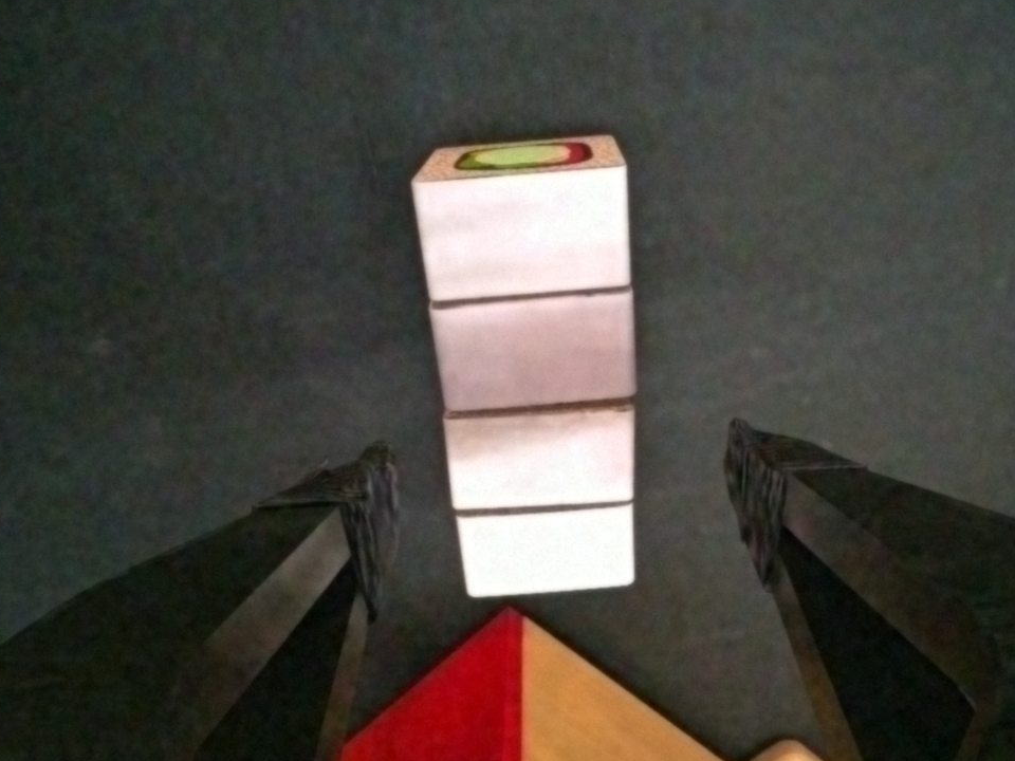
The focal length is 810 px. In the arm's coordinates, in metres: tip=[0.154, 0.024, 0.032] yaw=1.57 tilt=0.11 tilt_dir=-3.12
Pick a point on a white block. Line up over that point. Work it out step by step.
White block: pixel (564, 190)
Going straight down, the gripper lands at: (562, 424)
Error right in the image ≈ 0.001 m
Error up in the image ≈ 0.044 m
Image right, in the arm's axes = (cos(yaw), sin(yaw)) = (cos(1.57), sin(1.57)) = (0.001, 1.000)
Image up, in the arm's axes = (-sin(yaw), cos(yaw)) = (-1.000, 0.001)
Move = error right × image right + error up × image up = 0.001 × (0.001, 1.000) + 0.044 × (-1.000, 0.001) = (-0.044, 0.001) m
New position = tip + move = (0.154, 0.024) + (-0.044, 0.001) = (0.110, 0.025) m
Length of the move = √((-0.044)² + 0.001²) = 0.044 m
Lined up before moving (within 0.02 m)? 0.044 ≥ 0.02, so no
